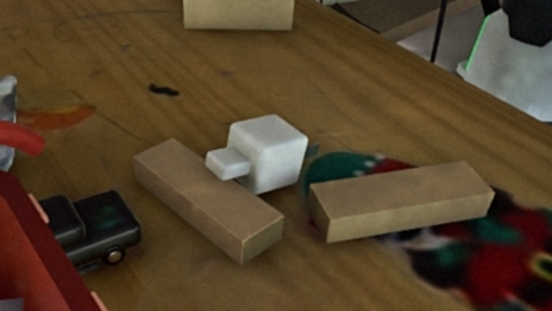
Prompt: Tell me the width of the wooden block near <403, 210> in the real world.
Response: 2.7 centimetres

Prompt: Can you estimate how long the wooden block near <403, 210> is?
Response: 7.8 centimetres

Prompt: Estimate the camera's range to the charger.
Response: 25.4 centimetres

